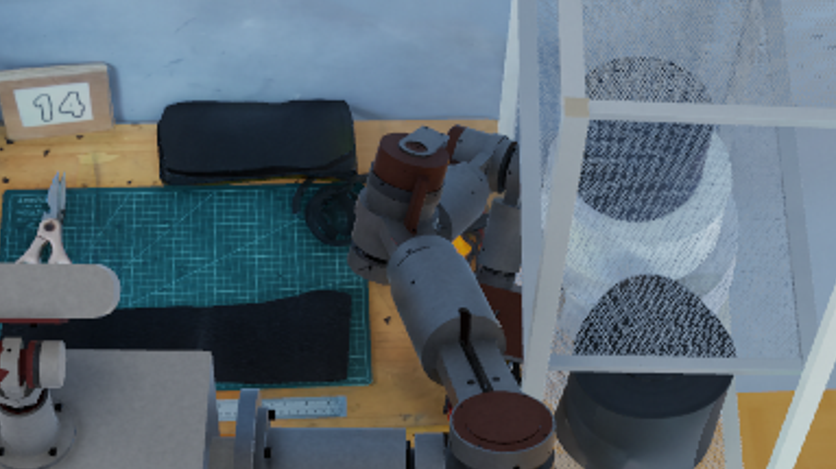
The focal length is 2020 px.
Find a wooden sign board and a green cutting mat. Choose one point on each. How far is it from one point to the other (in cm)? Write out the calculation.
Wooden sign board: at (66, 97), depth ≈ 255.9 cm
Green cutting mat: at (241, 262), depth ≈ 254.1 cm
Difference in the image plane ≈ 30.8 cm
Depth difference = 255.9 - 254.1 = 1.8 cm
Straight-line distance = sqrt(difference in the image plane^2 + depth difference^2) = sqrt(30.8^2 + 1.8^2) = 30.9 cm
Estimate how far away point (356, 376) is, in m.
2.467
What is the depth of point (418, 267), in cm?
193.8
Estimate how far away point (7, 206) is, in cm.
254.5
